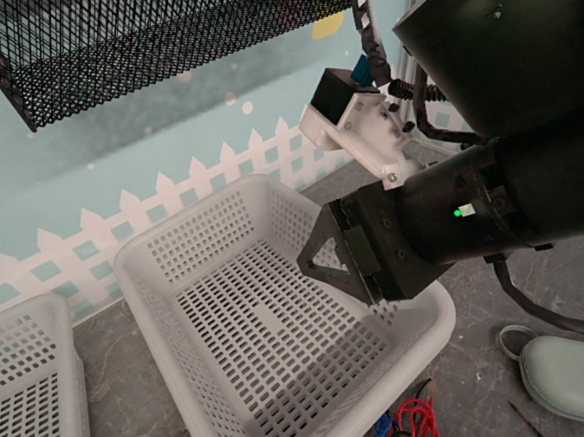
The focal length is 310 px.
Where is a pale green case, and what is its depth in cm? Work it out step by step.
Pixel: (550, 359)
Opposite edges: (540, 404), (557, 336)
Size in the image = √((557 - 540)² + (404 - 336)²) = 70 px
Real size ≈ 7.3 cm
Distance from the camera = focal length × real size / size in the image = 310 × 7.3 / 70 = 32.3 cm
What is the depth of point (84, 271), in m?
0.51
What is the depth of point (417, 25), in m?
0.11
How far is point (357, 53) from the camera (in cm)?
60.2
